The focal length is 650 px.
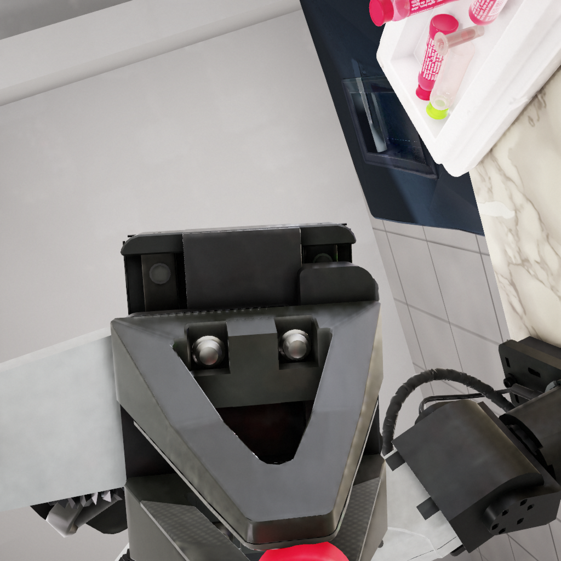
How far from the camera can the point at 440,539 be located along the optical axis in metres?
0.41

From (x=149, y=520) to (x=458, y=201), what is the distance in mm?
692

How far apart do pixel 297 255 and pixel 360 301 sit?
2.1 cm

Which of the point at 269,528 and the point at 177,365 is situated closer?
the point at 269,528

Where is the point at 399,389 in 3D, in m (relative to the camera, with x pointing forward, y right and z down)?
(0.516, 0.095, 0.087)

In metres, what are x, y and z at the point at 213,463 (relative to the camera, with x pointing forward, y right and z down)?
(0.111, -0.011, 0.031)

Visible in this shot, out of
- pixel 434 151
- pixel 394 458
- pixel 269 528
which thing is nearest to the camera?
pixel 269 528

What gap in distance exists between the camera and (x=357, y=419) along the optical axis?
4.88 inches

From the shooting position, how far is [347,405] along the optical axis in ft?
0.42

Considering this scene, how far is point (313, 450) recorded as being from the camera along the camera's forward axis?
11.3cm

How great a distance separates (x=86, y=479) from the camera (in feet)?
0.60

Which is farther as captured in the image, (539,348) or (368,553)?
(539,348)

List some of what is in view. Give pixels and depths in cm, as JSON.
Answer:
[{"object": "small pink tube", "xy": [468, 34], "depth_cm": 42.7}, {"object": "clear vial", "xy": [444, 100], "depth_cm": 48.1}]

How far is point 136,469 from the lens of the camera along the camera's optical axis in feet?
0.55

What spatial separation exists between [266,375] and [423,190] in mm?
732

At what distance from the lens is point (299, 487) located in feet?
0.34

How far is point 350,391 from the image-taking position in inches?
5.22

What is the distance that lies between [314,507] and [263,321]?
0.07 metres
